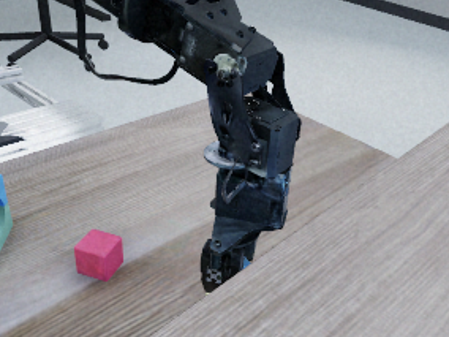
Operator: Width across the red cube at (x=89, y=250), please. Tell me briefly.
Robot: I'd estimate 4.4 cm.
